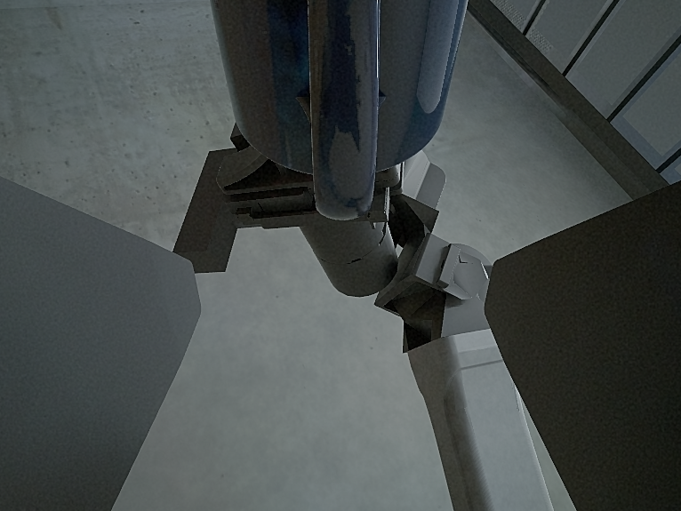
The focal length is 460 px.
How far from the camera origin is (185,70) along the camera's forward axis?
1241 millimetres

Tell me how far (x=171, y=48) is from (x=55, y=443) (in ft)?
4.697

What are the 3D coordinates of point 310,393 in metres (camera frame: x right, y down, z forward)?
(-0.055, 0.256, 0.862)

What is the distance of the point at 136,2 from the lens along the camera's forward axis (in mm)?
1348

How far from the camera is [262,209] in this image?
276mm

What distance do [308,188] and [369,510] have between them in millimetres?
708

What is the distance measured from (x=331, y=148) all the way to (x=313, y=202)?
16.0 centimetres

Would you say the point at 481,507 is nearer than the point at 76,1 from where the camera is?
Yes

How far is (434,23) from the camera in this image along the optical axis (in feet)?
0.417

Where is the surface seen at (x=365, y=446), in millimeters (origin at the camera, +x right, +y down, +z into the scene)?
(46, 343, 833)

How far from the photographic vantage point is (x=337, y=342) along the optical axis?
3.035 ft

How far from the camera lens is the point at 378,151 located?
0.157 meters

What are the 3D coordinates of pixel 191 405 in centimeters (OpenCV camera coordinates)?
(-26.0, 26.2, 81.0)

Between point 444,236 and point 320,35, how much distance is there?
105.4 cm

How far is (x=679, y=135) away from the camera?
119.1 centimetres

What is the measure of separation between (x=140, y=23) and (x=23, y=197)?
1.517 m

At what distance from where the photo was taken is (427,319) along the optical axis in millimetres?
327

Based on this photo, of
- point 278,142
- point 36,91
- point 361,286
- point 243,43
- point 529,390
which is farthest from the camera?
point 36,91

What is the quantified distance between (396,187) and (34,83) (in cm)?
121.3

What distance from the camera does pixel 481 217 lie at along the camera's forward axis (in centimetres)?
117.4

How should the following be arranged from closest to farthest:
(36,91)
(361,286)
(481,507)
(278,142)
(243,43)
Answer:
(243,43)
(278,142)
(481,507)
(361,286)
(36,91)

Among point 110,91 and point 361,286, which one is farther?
point 110,91

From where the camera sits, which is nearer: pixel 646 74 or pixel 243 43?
pixel 243 43
